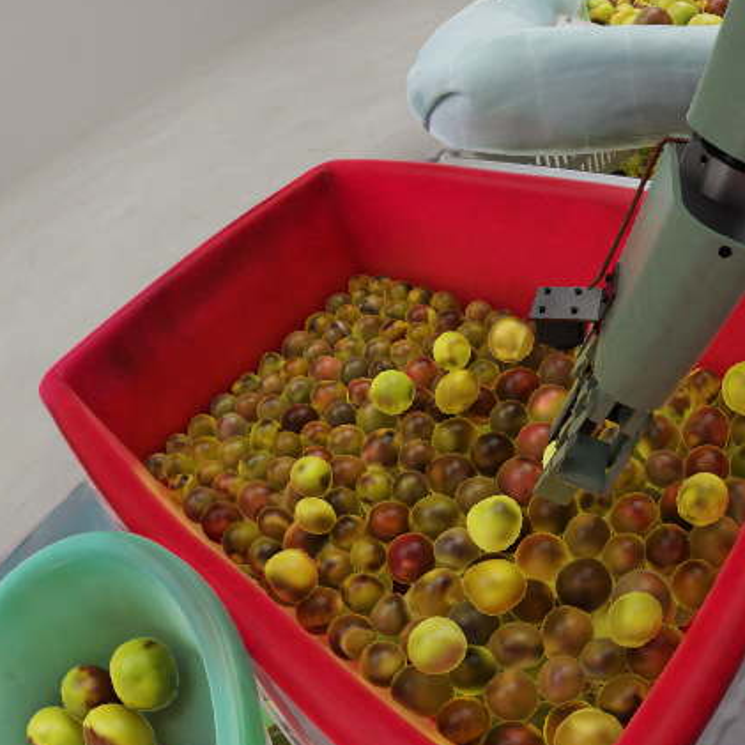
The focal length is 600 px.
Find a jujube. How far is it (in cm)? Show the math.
Position in the image: (492, 526)
Edge pixels: (475, 543), (515, 502)
Span in pixels = √((515 − 475)² + (543 − 502)²) = 57 px
Physical span ≈ 3.5 cm
Distance from the camera = focal length × physical span / span in pixels = 600 × 3.5 / 57 = 36.8 cm
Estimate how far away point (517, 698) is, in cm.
28.0
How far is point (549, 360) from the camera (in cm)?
47.1
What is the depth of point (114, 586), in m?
0.30
